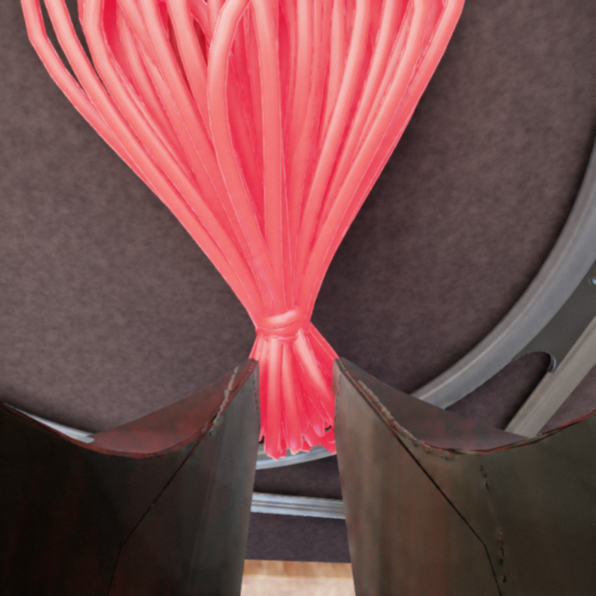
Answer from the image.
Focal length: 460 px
What's the front-to-back distance from the surface at (x=59, y=2) to the surface at (x=244, y=576), relative to the camera, in centimetres? Digits only. 26.0
how far away is the surface at (x=312, y=55) from the camera in this shot
I need it in centimetres. Digits only. 9.5
what depth is the surface at (x=72, y=41) at
I need it in centimetres. Digits only. 9.3
